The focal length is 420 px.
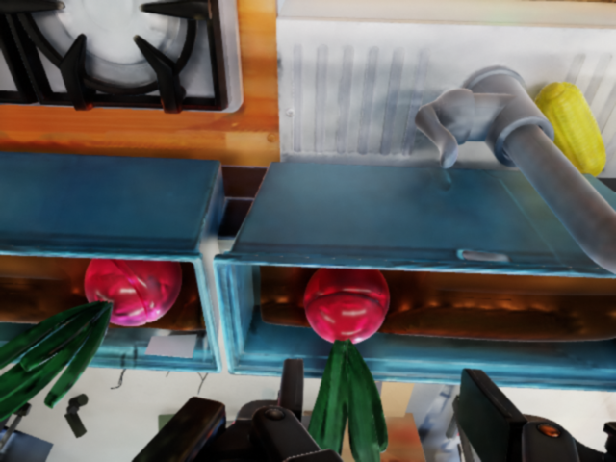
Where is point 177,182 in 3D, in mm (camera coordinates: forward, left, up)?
(276, 86, 32)

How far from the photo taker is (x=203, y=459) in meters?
0.101

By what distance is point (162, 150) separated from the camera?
1.173 feet

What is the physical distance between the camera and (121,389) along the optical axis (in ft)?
5.442

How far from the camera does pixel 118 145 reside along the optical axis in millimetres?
356

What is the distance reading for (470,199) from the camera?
0.871ft

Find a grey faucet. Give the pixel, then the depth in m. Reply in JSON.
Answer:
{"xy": [591, 230], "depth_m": 0.180}

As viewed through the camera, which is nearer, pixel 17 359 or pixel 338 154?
pixel 17 359

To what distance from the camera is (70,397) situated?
1706 millimetres

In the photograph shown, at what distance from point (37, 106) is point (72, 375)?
252mm

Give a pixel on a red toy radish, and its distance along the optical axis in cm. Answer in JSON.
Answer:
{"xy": [338, 314], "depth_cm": 23.4}

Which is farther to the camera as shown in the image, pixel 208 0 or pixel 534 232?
pixel 208 0

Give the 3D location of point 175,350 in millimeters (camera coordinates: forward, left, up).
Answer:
(271, 85, -77)

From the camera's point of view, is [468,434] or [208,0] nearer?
[468,434]

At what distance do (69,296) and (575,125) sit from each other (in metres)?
0.357

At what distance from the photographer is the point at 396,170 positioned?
296 millimetres

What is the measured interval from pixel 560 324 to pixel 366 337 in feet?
0.392

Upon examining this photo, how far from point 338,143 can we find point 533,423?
268 mm

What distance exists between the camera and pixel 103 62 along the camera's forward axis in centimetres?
29.8
